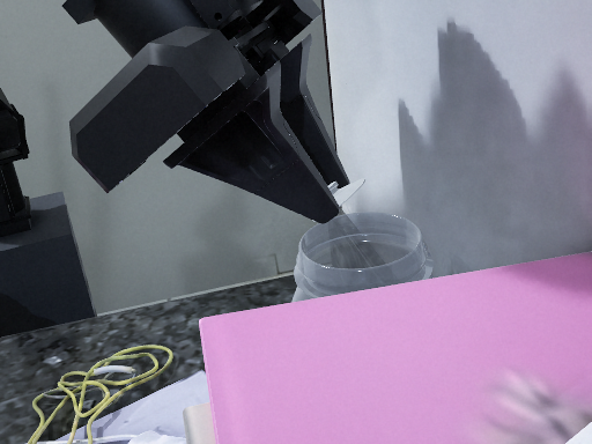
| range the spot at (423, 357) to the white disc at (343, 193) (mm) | 145 |
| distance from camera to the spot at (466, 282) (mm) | 214 |
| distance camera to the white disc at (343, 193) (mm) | 316 |
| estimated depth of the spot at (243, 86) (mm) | 261 |
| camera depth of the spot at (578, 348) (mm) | 178 |
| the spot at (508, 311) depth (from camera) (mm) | 197 |
